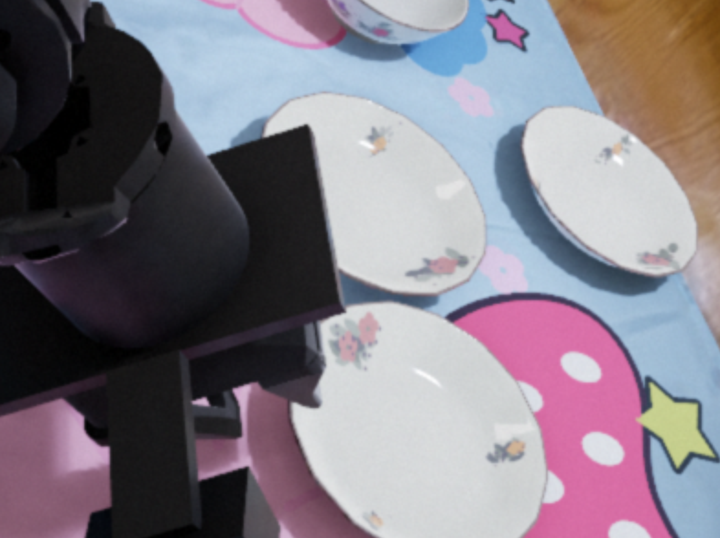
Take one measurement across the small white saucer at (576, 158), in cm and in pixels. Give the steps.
Actual span ~ 11.4 cm
Edge pixels: (531, 116), (683, 268)
Apparent span = sqrt((683 - 531)**2 + (268 - 116)**2) = 215 px
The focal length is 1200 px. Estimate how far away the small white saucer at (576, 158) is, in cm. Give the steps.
Depth = focal length * actual span / apparent span = 1200 * 11.4 / 215 = 63.6 cm
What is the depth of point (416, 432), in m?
0.48
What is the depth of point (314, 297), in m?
0.33
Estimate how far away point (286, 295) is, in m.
0.33
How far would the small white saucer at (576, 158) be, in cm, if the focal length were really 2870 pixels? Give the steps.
Depth = focal length * actual span / apparent span = 2870 * 11.4 / 215 = 152.2 cm
